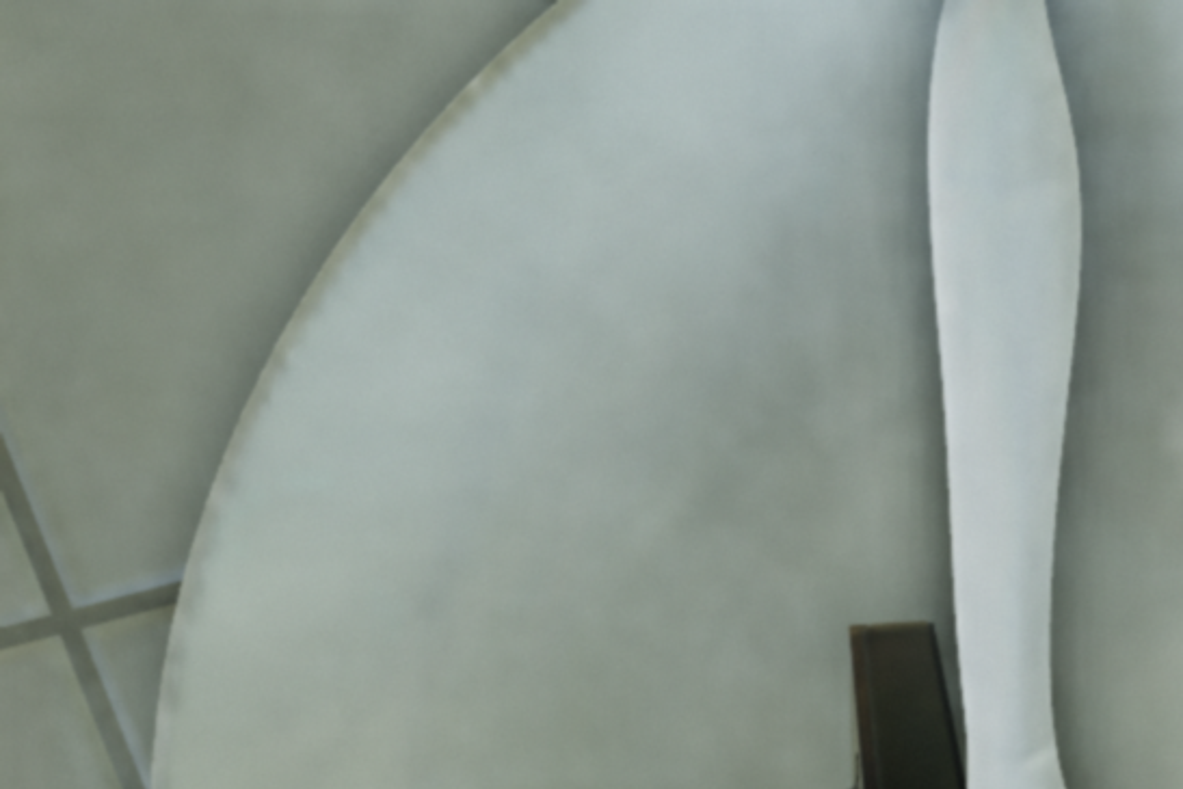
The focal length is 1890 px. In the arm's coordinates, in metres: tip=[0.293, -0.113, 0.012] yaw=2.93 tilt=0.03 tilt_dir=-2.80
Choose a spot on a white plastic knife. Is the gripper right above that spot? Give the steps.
White plastic knife: pixel (1002, 303)
Spot straight below the gripper: (1056, 600)
Offset right in the picture ≈ -0.008 m
Offset up in the picture ≈ 0.035 m
Picture right, in the arm's axes = (cos(yaw), sin(yaw)) = (cos(2.93), sin(2.93)) = (-0.978, 0.210)
Picture up, in the arm's axes = (-sin(yaw), cos(yaw)) = (-0.210, -0.978)
Move = offset right · picture right + offset up · picture up = -0.008 · (-0.978, 0.210) + 0.035 · (-0.210, -0.978) = (0.000, -0.036) m
Target = tip + move = (0.293, -0.113) + (0.000, -0.036) = (0.293, -0.149) m
Distance to move = √(0.000² + (-0.036)²) = 0.036 m
Lined up (within 0.02 m)? 0.036 ≥ 0.02, so no
